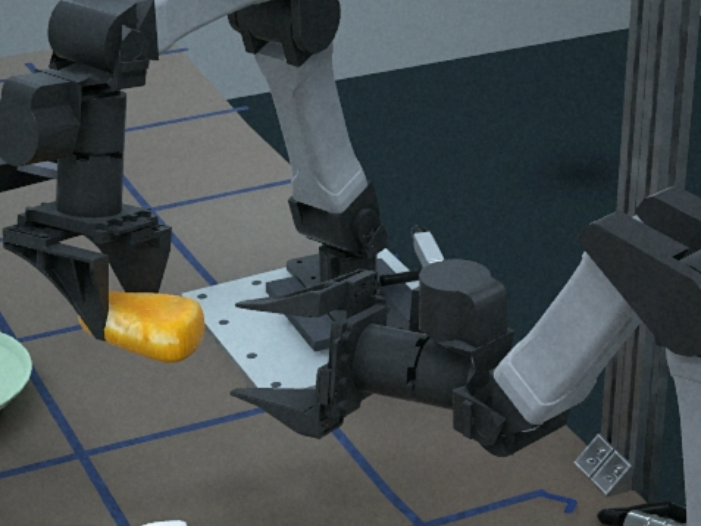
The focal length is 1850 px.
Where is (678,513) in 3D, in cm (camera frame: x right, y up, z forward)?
(29.9, -22.8, 168.8)

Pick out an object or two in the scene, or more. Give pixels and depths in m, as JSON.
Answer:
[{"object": "golden triangular pastry", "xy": [162, 319], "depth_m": 1.542}]

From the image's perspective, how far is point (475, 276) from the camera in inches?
58.11

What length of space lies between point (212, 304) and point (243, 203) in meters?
0.267

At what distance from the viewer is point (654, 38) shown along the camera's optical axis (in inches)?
60.61

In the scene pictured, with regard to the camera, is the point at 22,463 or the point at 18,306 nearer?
the point at 22,463

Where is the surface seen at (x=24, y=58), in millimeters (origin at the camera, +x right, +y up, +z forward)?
(-475, 298, 2691)

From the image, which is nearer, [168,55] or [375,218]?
[375,218]

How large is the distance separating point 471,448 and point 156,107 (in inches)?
36.01

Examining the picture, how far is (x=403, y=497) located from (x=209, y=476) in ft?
0.610

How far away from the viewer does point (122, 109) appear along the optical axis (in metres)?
1.575

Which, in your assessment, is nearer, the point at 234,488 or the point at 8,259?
the point at 234,488

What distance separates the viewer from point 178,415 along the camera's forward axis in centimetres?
185.1

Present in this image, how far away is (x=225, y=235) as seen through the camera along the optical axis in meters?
2.194

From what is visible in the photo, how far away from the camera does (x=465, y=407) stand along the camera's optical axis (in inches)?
57.16

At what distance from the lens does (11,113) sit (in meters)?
1.512

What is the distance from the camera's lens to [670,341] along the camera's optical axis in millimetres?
1257

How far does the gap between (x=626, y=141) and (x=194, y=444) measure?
52.0cm
